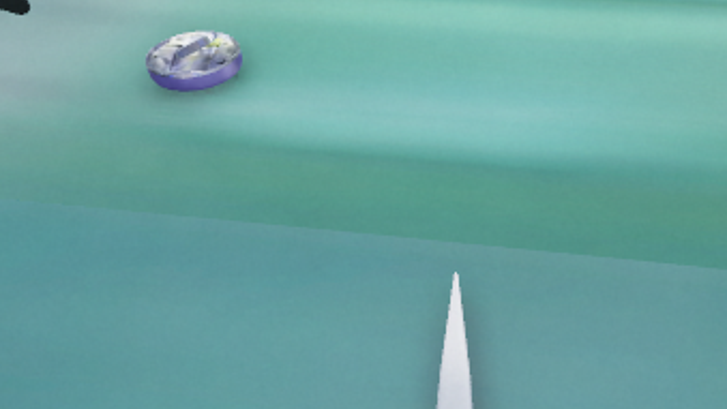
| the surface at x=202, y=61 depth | 12.3 inches |
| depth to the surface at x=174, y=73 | 11.9 inches |
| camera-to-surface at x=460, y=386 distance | 6.5 inches |
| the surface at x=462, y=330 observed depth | 7.0 inches |
